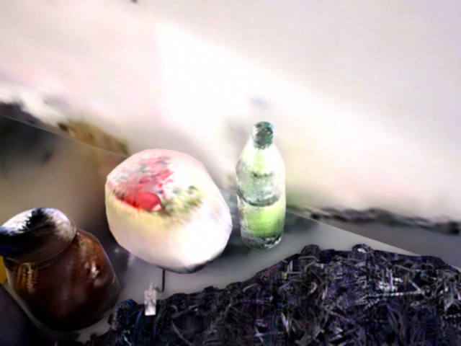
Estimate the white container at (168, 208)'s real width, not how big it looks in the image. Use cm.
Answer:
I'd estimate 15 cm.
